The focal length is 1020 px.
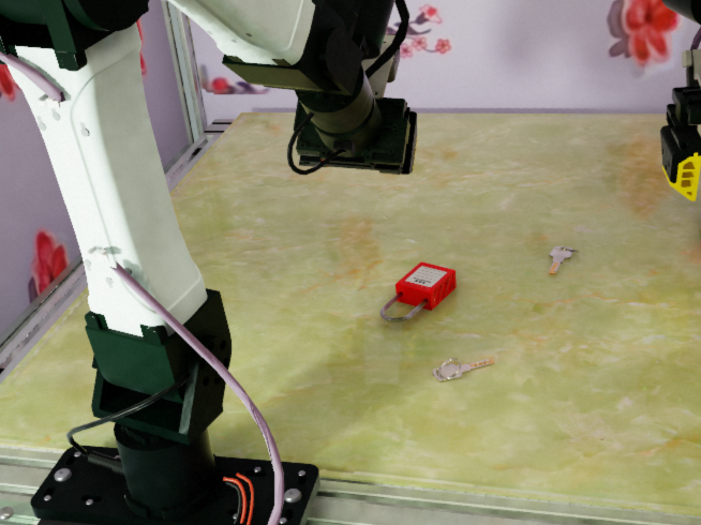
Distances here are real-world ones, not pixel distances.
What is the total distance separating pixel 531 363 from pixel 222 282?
1.079 feet

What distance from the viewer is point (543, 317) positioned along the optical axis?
90.1 centimetres

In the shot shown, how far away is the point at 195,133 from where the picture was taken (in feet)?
4.81

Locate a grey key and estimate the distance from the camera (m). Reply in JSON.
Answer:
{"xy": [458, 372], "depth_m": 0.828}

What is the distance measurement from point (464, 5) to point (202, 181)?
1.321ft

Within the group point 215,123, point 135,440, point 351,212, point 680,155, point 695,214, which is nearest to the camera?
point 135,440

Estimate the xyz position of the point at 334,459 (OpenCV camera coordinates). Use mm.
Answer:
(-12, 147, 764)

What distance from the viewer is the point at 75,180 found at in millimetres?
593

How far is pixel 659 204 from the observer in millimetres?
1063

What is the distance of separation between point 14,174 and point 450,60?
1.897 feet

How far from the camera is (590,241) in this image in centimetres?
101.0

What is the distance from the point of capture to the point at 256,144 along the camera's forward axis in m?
1.31

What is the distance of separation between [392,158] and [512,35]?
18.96 inches

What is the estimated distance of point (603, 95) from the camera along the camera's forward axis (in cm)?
131.4

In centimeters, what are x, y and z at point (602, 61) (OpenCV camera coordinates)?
(31.7, -25.2, 129.4)

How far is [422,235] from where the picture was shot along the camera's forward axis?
1055mm

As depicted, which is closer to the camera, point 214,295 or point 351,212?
point 214,295

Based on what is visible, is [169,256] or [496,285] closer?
[169,256]
